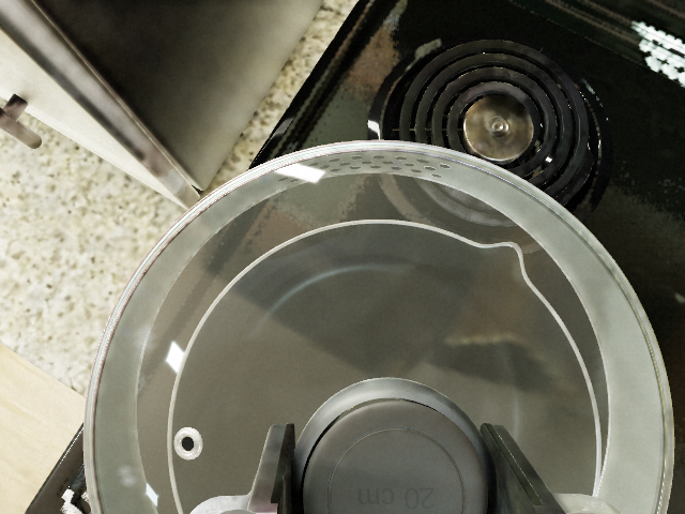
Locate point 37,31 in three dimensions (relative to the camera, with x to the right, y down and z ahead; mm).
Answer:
(-120, -89, 182)

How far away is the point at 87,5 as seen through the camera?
20.1 cm

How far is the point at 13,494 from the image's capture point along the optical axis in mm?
1155

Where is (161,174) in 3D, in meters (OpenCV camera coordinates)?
(-0.126, -0.058, 0.320)

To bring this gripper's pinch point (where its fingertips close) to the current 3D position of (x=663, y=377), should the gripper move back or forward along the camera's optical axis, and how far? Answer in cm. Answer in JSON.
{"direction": "forward", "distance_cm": 3.0}

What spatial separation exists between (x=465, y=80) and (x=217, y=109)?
192 mm

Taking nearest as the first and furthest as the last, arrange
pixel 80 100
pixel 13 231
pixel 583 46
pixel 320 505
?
pixel 320 505 → pixel 80 100 → pixel 583 46 → pixel 13 231

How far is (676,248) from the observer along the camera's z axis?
34.2cm

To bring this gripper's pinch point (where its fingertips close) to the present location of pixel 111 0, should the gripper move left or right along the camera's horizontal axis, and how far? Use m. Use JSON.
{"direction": "left", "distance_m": 0.119}

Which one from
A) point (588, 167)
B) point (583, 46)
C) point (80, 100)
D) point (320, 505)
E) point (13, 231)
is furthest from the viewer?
point (13, 231)

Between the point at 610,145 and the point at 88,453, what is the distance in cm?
38.7

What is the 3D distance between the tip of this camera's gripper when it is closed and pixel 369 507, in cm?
2.4

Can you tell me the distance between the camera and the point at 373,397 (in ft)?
0.371

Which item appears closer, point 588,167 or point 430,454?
point 430,454

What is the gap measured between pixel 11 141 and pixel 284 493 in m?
0.461

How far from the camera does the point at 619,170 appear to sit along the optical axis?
0.354 m

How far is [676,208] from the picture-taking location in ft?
1.140

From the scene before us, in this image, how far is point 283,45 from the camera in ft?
1.343

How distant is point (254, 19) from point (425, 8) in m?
0.145

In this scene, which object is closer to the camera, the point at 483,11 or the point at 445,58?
the point at 445,58

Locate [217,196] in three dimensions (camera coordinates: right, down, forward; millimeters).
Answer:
(-44, -22, 164)

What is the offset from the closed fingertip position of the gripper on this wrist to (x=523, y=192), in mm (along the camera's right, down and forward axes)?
(52, -78, 34)

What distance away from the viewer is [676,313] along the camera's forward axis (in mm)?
332

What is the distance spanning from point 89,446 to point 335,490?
3.96 inches

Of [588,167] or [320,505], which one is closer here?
[320,505]

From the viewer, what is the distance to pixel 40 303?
1.286ft

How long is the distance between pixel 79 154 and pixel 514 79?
0.379 metres
